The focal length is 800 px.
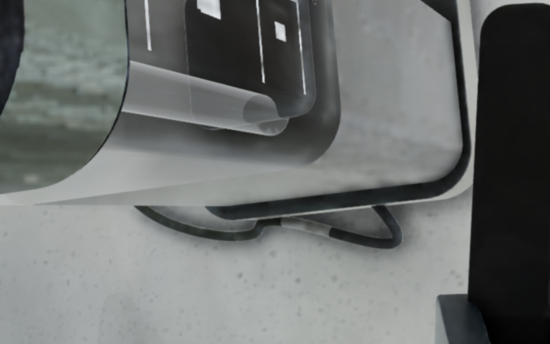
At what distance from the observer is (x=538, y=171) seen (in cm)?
14.9

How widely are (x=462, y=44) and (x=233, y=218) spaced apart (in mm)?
166

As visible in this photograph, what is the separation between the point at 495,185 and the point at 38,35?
91 millimetres

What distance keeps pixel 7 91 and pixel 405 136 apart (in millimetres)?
211

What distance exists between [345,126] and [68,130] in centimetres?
13.4

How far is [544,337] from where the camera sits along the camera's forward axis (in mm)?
147

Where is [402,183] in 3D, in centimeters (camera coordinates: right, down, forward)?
(6.6, 0.6, 41.0)

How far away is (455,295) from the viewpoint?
158 mm

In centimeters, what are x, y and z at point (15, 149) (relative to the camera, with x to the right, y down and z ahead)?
(-4.9, -0.4, 15.8)

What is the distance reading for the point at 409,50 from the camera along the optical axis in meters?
0.349

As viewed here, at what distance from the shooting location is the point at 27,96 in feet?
0.500

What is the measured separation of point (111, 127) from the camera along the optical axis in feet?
0.577

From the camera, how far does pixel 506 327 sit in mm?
150

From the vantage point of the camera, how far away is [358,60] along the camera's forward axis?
11.63 inches

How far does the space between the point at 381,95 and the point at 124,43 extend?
0.158m

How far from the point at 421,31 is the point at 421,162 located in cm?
6.1

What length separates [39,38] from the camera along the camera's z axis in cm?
15.2

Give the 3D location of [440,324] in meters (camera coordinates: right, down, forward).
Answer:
(0.032, 0.029, 0.152)
